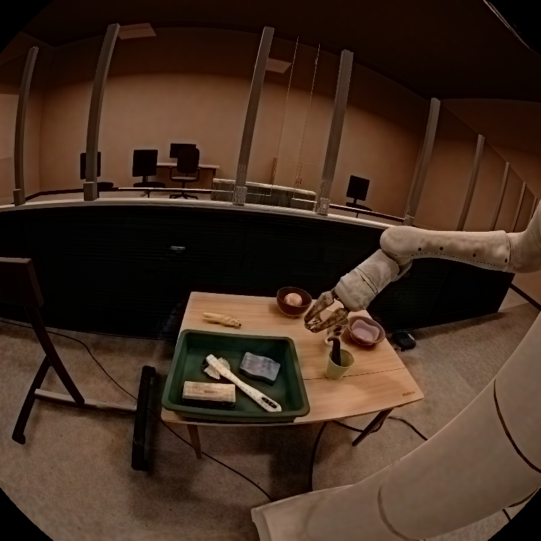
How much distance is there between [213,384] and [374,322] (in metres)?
0.66

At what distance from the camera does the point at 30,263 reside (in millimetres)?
389

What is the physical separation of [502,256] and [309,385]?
1.976ft

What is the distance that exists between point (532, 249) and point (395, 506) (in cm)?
51.2

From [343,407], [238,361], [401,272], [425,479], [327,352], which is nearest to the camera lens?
[425,479]

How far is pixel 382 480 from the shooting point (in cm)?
22.0

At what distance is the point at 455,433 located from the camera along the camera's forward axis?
0.15 m

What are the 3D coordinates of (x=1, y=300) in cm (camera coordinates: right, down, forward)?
(-80.3, 8.9, 38.0)

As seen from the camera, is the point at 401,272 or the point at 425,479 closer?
the point at 425,479

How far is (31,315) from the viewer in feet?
1.50

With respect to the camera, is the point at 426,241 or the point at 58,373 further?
the point at 58,373

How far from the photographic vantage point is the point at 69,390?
62.1 centimetres

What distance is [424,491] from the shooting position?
5.31 inches

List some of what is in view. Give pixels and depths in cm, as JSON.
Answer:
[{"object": "dark round bowl", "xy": [305, 295], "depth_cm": 97.8}, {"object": "green cup", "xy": [339, 372], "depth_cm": 62.8}, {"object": "brush", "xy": [218, 368], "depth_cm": 60.1}, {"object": "block eraser", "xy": [195, 389], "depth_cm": 52.3}, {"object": "dark rounded bag", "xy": [403, 340], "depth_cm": 150.0}]

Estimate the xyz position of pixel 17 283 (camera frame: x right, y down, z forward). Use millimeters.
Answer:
(-679, 35, 380)

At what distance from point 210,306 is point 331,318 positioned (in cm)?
53.5

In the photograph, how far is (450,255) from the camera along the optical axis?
414mm

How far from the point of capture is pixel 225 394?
530 mm
